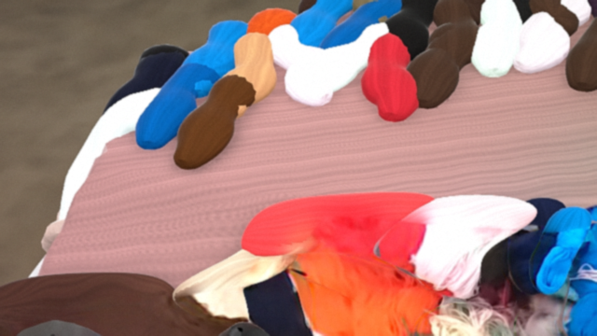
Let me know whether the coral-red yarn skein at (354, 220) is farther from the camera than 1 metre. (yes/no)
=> Yes.
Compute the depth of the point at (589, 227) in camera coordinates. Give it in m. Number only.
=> 1.41
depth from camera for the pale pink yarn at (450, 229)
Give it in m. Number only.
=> 1.44
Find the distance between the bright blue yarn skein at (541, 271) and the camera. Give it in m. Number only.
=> 1.41
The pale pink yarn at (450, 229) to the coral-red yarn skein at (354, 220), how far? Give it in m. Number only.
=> 0.14
